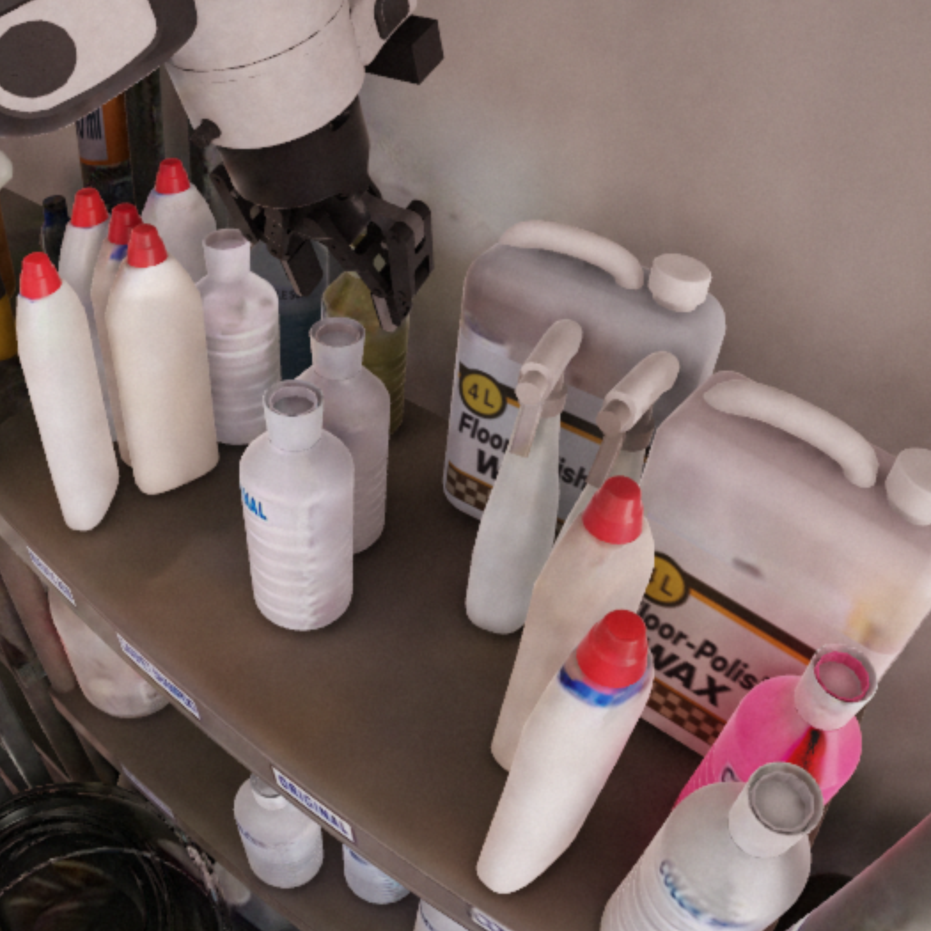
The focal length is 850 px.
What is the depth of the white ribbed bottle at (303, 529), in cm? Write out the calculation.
Physical size ~ 8.1 cm
Opposite edges: (246, 529), (352, 529)
Apparent size = 352 - 246 = 106 px
Depth = focal length * physical size / apparent size = 850 * 8.1 / 106 = 65.0 cm
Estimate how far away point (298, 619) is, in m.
0.663
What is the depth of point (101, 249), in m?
0.682
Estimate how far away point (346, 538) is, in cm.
63.6
